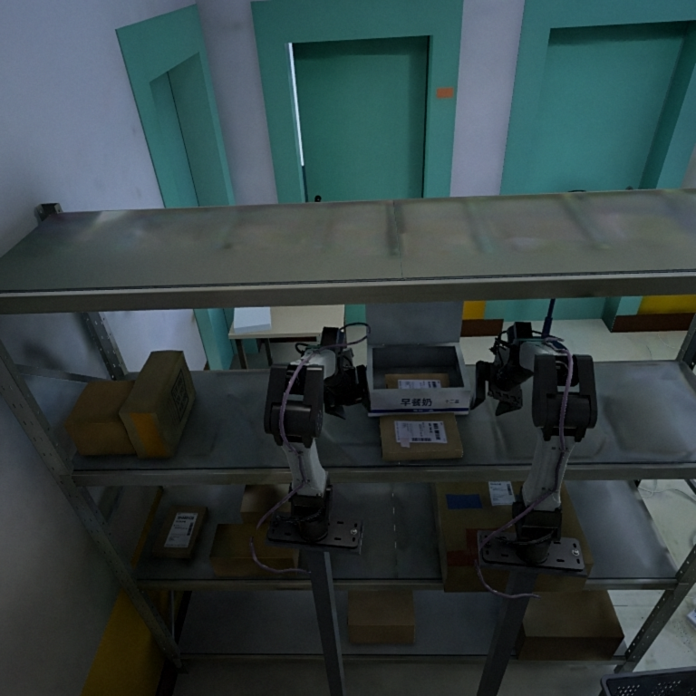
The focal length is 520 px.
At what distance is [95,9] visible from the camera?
1614 mm

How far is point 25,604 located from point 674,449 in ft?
5.279

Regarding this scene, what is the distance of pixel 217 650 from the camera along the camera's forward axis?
6.586 feet

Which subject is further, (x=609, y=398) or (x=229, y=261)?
(x=609, y=398)

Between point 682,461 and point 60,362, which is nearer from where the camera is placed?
point 682,461

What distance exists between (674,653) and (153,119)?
294.8 centimetres

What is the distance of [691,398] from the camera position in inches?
55.79

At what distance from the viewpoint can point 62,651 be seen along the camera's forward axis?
53.38 inches

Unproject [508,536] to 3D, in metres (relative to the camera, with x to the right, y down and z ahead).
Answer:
(0.343, 0.401, 1.102)

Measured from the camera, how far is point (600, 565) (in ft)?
5.314

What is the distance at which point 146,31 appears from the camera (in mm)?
1972

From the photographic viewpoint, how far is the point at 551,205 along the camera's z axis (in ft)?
3.882

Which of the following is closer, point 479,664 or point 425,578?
point 425,578

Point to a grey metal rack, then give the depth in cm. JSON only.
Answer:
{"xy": [324, 242], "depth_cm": 109.2}

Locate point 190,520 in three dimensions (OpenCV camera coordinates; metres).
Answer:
(-0.544, 0.597, 1.787)

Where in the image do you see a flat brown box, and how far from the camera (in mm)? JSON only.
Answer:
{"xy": [184, 540], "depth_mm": 1728}

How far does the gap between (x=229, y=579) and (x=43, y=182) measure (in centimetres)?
127.3

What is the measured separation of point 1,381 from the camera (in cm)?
112.3

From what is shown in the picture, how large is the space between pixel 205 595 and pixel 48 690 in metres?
0.920
